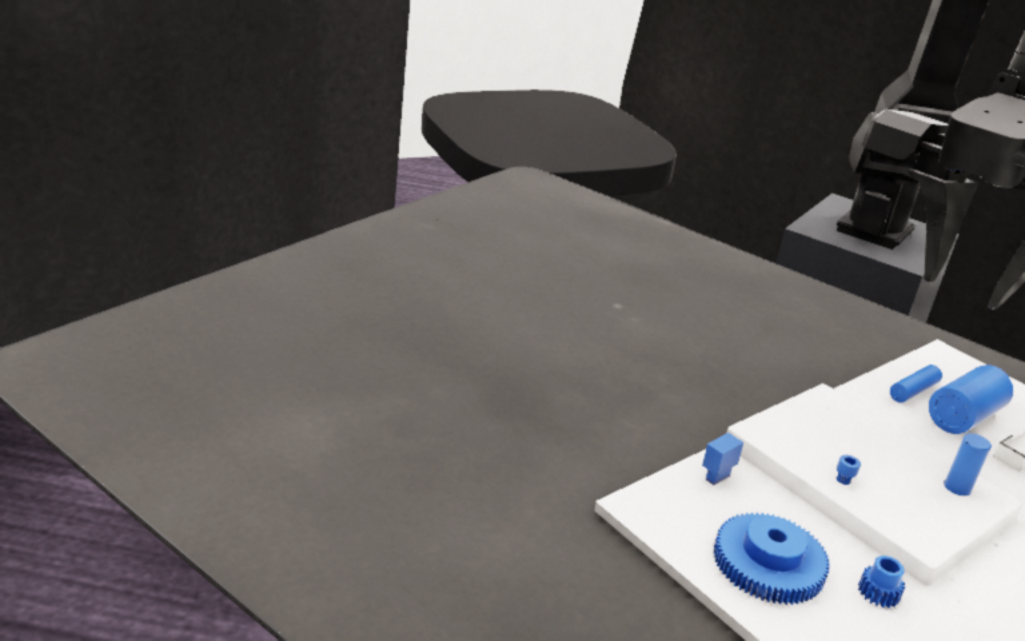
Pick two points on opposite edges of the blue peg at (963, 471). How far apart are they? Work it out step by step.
Actual size: about 3.9 cm
Opposite edges: (954, 493), (980, 435)
Size in the image = sqrt((980 - 954)^2 + (493 - 435)^2) = 64 px
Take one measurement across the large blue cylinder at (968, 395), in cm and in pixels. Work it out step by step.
Actual size: about 3.3 cm
Opposite edges: (958, 378), (983, 420)
Size in the image = sqrt((983 - 958)^2 + (420 - 378)^2) = 49 px
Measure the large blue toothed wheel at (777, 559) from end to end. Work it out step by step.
Actual size: about 6.3 cm
Opposite edges: (714, 544), (828, 572)
Size in the image = sqrt((828 - 714)^2 + (572 - 544)^2) = 117 px
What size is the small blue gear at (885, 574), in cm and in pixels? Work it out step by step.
Actual size: about 2.6 cm
Opposite edges: (874, 602), (893, 558)
Size in the image = sqrt((893 - 874)^2 + (602 - 558)^2) = 48 px
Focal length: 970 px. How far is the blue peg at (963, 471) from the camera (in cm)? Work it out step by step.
Depth = focal length * actual size / size in the image = 970 * 3.9 / 64 = 59.1 cm
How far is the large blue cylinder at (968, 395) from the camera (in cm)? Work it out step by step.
Depth = focal length * actual size / size in the image = 970 * 3.3 / 49 = 65.3 cm
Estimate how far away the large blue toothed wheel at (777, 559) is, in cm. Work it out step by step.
Depth = focal length * actual size / size in the image = 970 * 6.3 / 117 = 52.2 cm
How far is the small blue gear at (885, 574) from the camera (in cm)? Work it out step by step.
Depth = focal length * actual size / size in the image = 970 * 2.6 / 48 = 52.5 cm
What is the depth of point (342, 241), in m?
0.853
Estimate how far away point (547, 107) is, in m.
2.116
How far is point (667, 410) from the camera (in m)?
0.682
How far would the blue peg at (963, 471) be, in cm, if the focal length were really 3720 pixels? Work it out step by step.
Depth = focal length * actual size / size in the image = 3720 * 3.9 / 64 = 226.7 cm
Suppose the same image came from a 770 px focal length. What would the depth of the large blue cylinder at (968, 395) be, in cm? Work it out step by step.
Depth = focal length * actual size / size in the image = 770 * 3.3 / 49 = 51.9 cm
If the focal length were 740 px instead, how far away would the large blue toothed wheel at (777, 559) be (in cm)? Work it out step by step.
Depth = focal length * actual size / size in the image = 740 * 6.3 / 117 = 39.8 cm
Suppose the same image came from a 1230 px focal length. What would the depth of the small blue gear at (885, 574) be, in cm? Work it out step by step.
Depth = focal length * actual size / size in the image = 1230 * 2.6 / 48 = 66.6 cm
